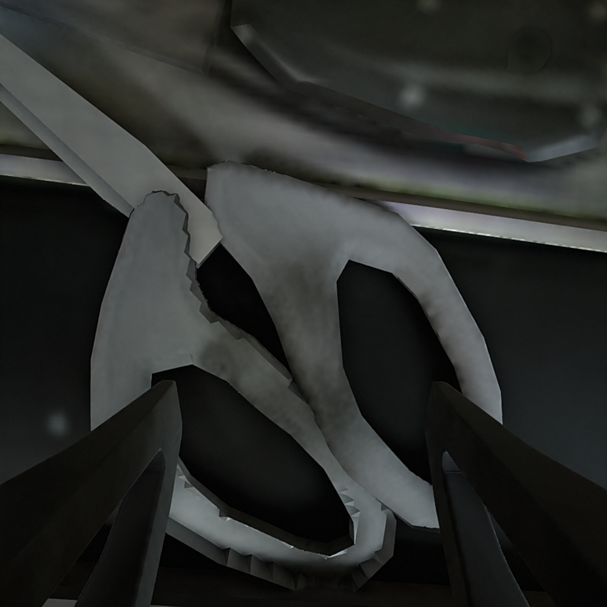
direct distance the scissors near (146, 275)–point (529, 53) (metres)	0.12
camera-to-scissors near (146, 275) distance (metres)	0.13
point (191, 593) depth from viewpoint (metres)	0.12
distance between point (406, 453) and point (506, 156) (metres)	0.09
point (503, 192) z-depth (metres)	0.15
